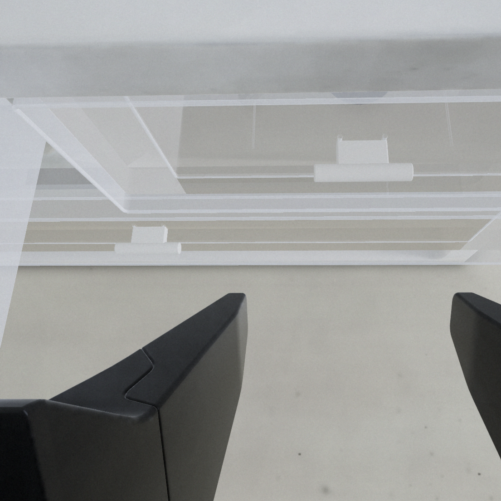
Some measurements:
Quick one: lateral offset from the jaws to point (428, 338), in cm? Just about 7.0 centimetres right.
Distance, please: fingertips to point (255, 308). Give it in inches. 8.0 inches.
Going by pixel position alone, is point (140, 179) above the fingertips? Yes.
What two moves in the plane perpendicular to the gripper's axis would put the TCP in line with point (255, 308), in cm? You'd move 4.0 centimetres left and 9.3 centimetres down.
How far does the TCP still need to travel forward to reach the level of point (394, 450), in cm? 12.4 centimetres ahead.
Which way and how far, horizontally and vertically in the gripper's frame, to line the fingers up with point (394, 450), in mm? Shift 45 millimetres right and 157 millimetres down.
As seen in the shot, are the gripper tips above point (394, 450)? Yes.
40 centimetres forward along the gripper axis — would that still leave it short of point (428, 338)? no
